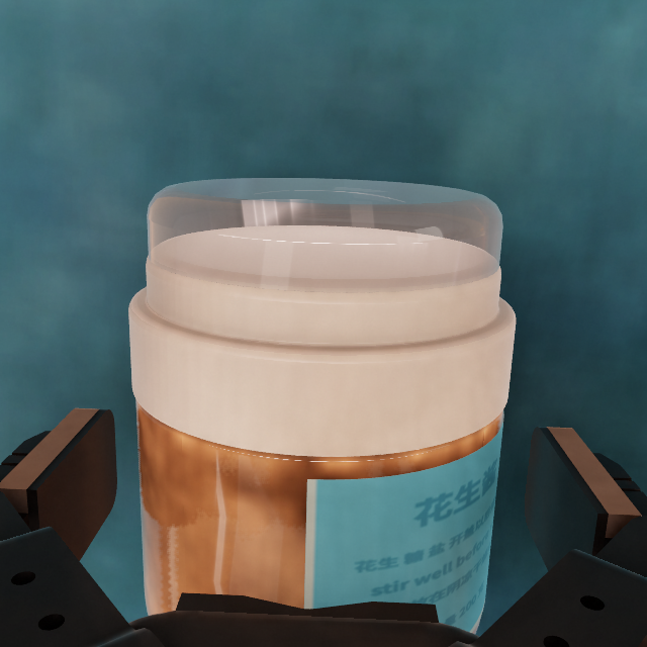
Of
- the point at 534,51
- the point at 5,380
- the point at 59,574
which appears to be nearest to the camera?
the point at 59,574

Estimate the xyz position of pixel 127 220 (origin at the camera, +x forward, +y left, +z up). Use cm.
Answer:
(17.0, 4.7, 2.5)

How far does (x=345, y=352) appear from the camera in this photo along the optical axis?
4.05 inches

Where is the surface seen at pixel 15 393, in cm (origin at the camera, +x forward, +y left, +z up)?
(18.2, 7.9, -1.8)

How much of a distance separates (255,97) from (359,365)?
8.5 centimetres

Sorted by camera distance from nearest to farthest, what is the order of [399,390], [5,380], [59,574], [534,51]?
[59,574] → [399,390] → [534,51] → [5,380]

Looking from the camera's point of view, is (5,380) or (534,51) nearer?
(534,51)

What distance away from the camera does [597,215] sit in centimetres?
16.7

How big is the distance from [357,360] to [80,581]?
46mm

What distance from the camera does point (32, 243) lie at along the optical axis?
0.172 m

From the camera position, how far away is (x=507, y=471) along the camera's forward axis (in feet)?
0.606

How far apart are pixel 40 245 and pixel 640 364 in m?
0.150

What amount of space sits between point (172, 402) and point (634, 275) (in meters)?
0.117

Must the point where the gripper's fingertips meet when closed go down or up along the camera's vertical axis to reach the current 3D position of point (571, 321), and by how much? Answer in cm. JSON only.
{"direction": "up", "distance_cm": 2.7}

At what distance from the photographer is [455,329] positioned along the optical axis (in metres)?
0.112

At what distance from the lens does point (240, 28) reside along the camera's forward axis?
15.8cm

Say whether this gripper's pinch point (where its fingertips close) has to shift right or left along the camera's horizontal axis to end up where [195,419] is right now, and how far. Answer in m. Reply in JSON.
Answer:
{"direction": "left", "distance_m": 0.020}

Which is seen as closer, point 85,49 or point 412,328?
point 412,328

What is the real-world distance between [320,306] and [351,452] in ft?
0.073

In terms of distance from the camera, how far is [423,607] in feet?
0.281

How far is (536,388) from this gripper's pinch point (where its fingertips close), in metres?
0.061

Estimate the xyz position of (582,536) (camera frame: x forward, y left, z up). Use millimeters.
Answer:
(113, -41, -34)

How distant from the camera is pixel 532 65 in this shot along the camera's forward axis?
0.159 metres

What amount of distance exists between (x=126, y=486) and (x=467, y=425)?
109mm

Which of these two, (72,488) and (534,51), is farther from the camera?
(534,51)

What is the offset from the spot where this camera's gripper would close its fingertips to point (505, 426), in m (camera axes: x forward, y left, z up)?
(0.029, -0.047, 0.001)

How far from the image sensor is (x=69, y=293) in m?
0.175
